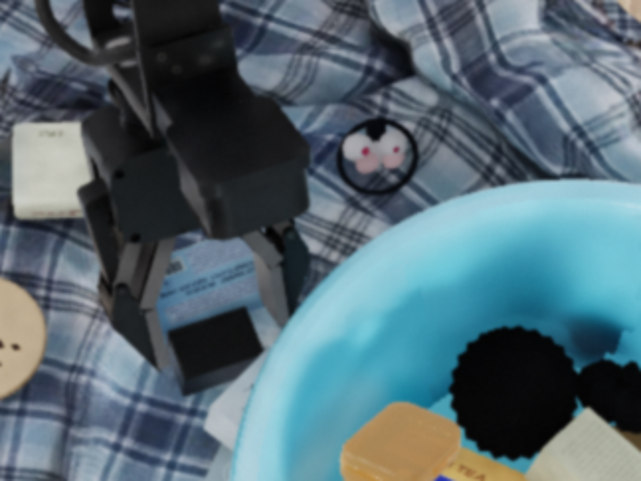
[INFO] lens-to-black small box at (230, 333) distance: 69.5 cm
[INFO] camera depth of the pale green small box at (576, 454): 64.3 cm
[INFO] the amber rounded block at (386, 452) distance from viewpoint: 64.1 cm
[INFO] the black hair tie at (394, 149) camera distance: 77.0 cm
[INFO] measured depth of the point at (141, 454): 69.1 cm
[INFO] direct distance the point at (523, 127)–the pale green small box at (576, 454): 17.6 cm
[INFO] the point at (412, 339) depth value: 66.8 cm
